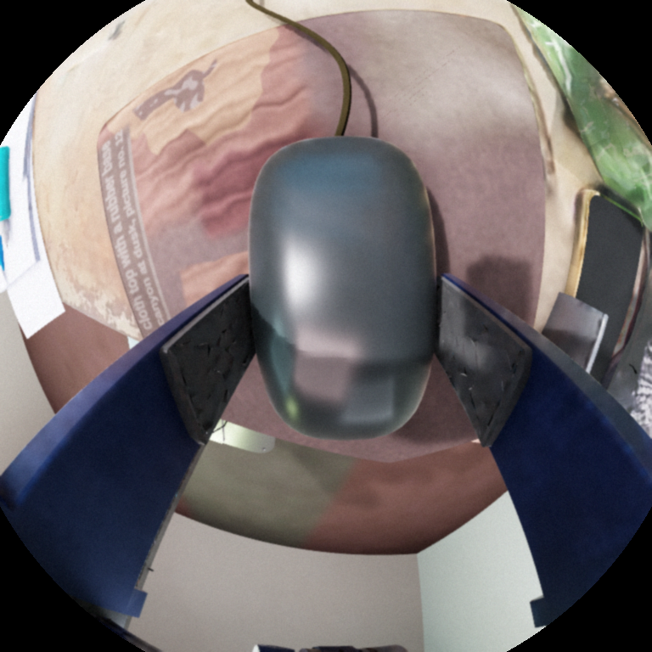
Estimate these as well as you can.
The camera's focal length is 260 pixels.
(1) Give the depth of the black computer mouse at (317, 201) relative to the camera. Measure in centimeters.
Solution: 5.5 cm.
(2) Give the depth of the surface at (492, 403) relative to the camera. Measure in centimeters.
Solution: 4.3 cm.
(3) Give the depth of the surface at (233, 189) relative to the camera. Measure in centimeters.
Solution: 8.8 cm.
(4) Give the depth of the surface at (130, 272) relative to the camera. Measure in centimeters.
Solution: 10.6 cm.
